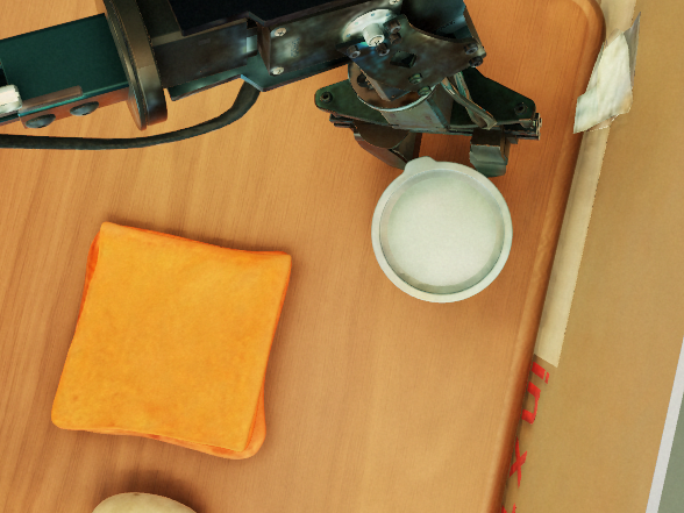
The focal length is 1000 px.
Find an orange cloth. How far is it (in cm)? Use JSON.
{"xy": [162, 300], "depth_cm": 51.6}
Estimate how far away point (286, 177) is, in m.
0.526
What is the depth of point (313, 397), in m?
0.523
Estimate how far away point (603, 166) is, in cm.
48.5
